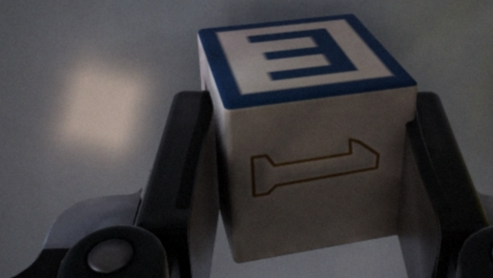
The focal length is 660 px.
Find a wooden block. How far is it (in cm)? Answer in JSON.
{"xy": [277, 112], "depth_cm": 9.6}
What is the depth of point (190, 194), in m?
0.087
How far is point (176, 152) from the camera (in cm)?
9.6
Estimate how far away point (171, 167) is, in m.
0.093
